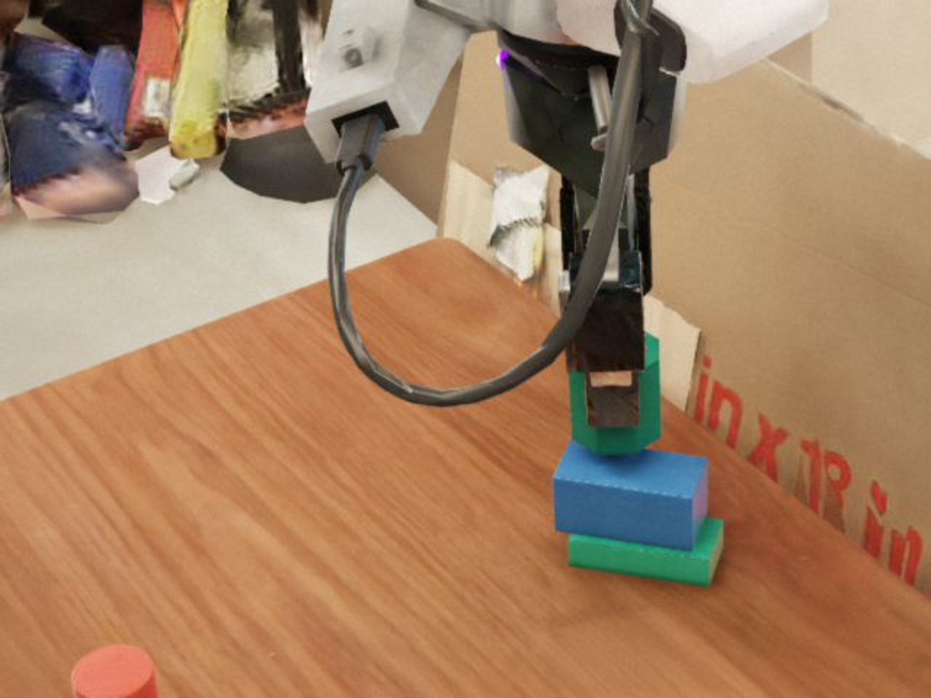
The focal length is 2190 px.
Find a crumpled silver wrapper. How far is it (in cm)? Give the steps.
Pixel: (522, 217)
Edge pixels: (511, 268), (522, 171)
Apparent size = sqrt((522 - 511)**2 + (268 - 171)**2) = 98 px
Real size ~ 5.1 cm
Distance from the camera = focal length * real size / apparent size = 2190 * 5.1 / 98 = 114.0 cm
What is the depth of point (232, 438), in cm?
101.5
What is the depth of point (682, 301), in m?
1.036
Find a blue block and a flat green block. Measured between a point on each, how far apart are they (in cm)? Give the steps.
Blue block: at (666, 487), depth ~ 89.8 cm
Flat green block: at (690, 570), depth ~ 91.0 cm
Offset across the image ~ 3.7 cm
Depth offset = 91.0 - 89.8 = 1.2 cm
Total distance = sqrt(offset across the image**2 + depth offset**2) = sqrt(3.7**2 + 1.2**2) = 3.9 cm
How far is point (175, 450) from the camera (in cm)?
100.9
